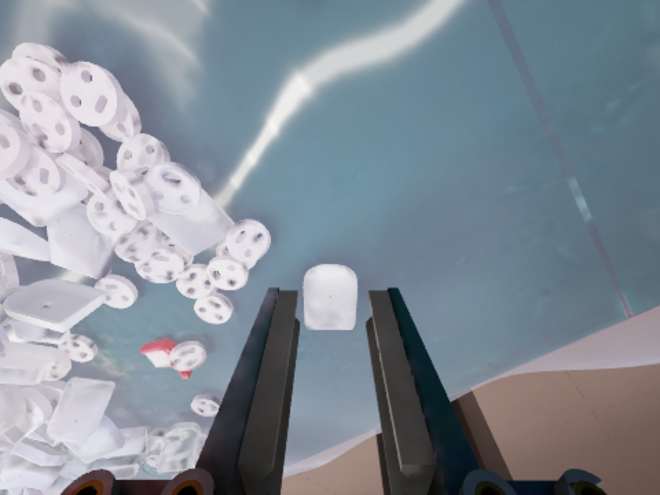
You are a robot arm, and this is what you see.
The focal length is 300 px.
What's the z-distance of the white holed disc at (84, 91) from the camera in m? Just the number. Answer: 0.088
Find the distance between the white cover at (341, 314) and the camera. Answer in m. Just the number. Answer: 0.125
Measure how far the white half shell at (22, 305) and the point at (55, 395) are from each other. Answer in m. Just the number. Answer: 0.079
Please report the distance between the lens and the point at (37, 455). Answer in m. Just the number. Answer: 0.184
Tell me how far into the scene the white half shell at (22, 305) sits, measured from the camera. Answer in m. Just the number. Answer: 0.128
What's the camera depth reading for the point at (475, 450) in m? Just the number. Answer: 0.409
